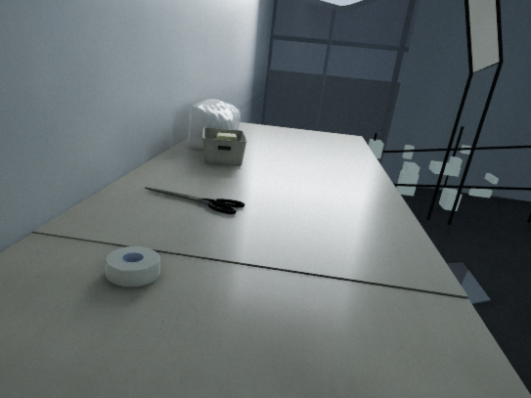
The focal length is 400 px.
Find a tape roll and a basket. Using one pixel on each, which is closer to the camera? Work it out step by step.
Tape roll: at (128, 260), depth ≈ 57.5 cm
Basket: at (227, 149), depth ≈ 112.5 cm
Compare the depths: 57.5 < 112.5
Answer: tape roll
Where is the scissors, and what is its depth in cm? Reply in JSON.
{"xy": [213, 205], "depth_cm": 82.0}
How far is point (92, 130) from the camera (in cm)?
80.3
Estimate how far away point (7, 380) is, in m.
0.375
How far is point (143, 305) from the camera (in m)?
0.503
